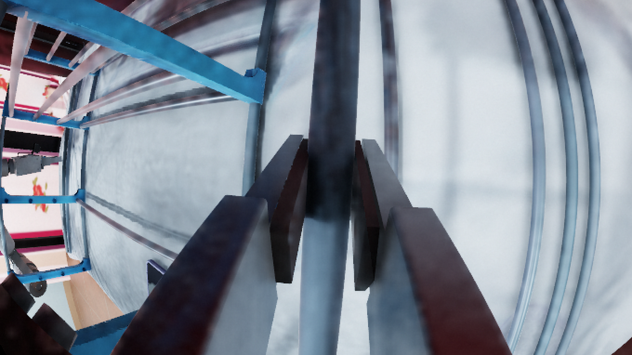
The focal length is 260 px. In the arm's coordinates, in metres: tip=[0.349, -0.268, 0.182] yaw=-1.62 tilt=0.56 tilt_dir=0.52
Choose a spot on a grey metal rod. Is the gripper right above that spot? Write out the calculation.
Grey metal rod: pixel (393, 88)
Spot straight below the gripper: (383, 171)
Gap right in the image: about 0.007 m
Gap up in the image: about 0.069 m
Image right, in the arm's axes = (cos(yaw), sin(yaw)) = (cos(-1.62), sin(-1.62)) = (-0.049, -0.999)
Image up, in the arm's axes = (-sin(yaw), cos(yaw)) = (0.999, -0.049)
Move = gap right * image right + gap up * image up = 0.007 * (-0.049, -0.999) + 0.069 * (0.999, -0.049) = (0.069, -0.010) m
Target = tip + move = (0.349, -0.268) + (0.069, -0.010) = (0.418, -0.278) m
Length of the move = sqrt(0.069^2 + (-0.010)^2) = 0.070 m
Lined up (within 0.02 m)? 0.070 >= 0.02, so no
